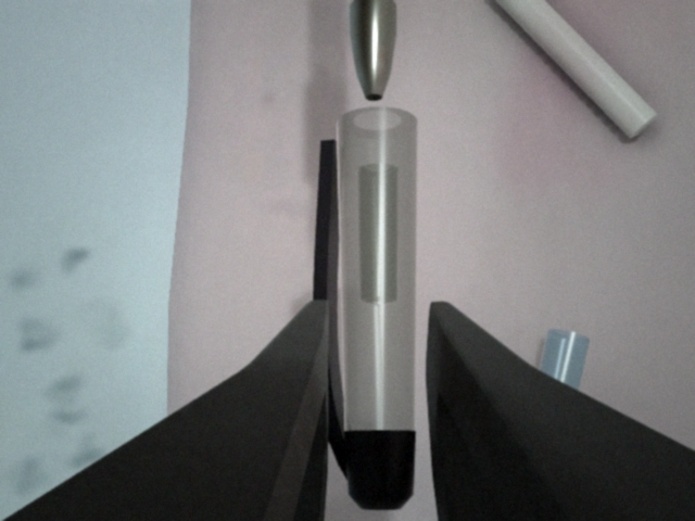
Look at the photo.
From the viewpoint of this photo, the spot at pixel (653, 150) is 204mm away.
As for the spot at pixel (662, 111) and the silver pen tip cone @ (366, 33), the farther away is the spot at pixel (662, 111).
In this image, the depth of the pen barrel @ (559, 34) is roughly 202mm.
